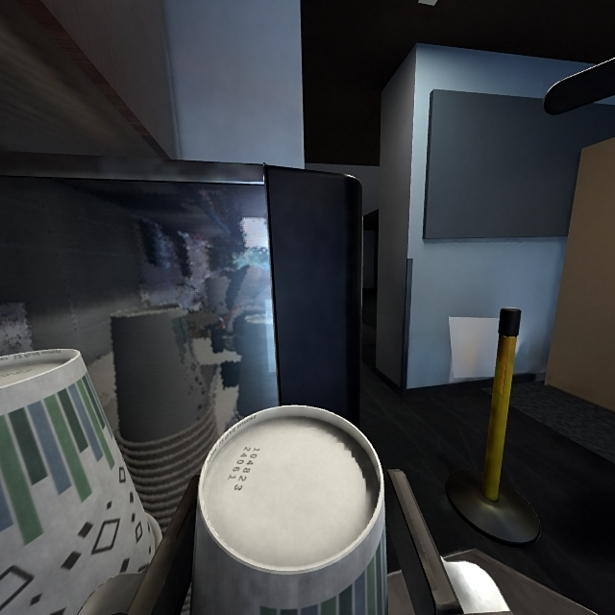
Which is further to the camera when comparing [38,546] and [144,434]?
[144,434]

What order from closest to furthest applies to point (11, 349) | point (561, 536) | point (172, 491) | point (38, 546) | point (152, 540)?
point (38, 546) → point (152, 540) → point (11, 349) → point (172, 491) → point (561, 536)

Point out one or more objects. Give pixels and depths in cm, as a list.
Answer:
- stanchion (515, 526): 106.4 cm

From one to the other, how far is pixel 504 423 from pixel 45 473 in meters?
1.49

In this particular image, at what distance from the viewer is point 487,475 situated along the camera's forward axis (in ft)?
3.79

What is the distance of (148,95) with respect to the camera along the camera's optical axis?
39.9 centimetres

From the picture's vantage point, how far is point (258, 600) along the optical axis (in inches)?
1.97

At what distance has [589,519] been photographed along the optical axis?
1116 mm

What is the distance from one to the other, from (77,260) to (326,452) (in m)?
0.18

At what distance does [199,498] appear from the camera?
63mm

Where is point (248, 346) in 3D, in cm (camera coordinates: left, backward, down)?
(4.5, -18.0, 3.0)

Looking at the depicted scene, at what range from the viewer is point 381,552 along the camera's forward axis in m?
0.06

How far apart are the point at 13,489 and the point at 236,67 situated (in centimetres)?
77.9

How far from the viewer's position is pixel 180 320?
0.548 ft

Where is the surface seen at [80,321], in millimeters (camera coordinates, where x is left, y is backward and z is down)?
(150, -155, 9)

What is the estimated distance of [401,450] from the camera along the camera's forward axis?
1.56 metres

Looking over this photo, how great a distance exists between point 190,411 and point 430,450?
186.2 centimetres
